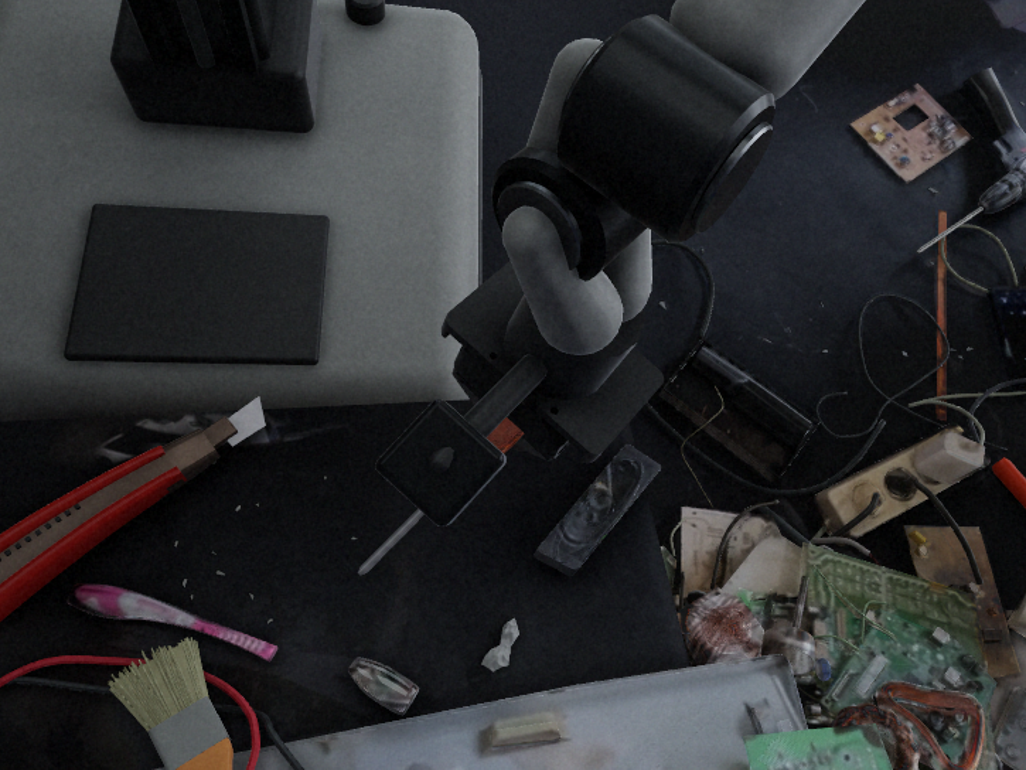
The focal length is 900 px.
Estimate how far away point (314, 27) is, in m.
0.858
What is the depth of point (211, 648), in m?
0.503
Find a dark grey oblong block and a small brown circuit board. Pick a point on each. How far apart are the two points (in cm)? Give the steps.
Dark grey oblong block: at (633, 474), depth: about 56.8 cm
Small brown circuit board: at (931, 135), depth: about 128.9 cm
Gap across the image: about 58.1 cm
Depth gap = 128.9 - 56.8 = 72.1 cm
Total distance = sqrt(gap across the image^2 + depth gap^2) = sqrt(58.1^2 + 72.1^2) = 92.6 cm
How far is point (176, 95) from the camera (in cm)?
80.7
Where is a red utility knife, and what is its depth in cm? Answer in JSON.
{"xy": [16, 555], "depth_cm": 48.2}
